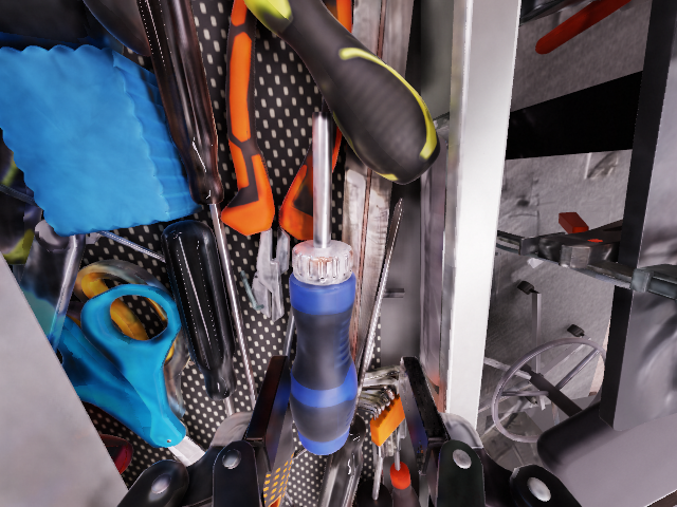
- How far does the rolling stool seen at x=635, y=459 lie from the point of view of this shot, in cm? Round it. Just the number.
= 68
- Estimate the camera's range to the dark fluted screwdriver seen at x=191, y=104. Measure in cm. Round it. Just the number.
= 10
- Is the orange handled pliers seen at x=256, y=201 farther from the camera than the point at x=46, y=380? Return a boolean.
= true
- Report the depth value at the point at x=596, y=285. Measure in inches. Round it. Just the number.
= 46
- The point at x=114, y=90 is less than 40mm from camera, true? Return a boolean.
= false
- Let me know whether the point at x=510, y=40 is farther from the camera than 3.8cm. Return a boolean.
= true
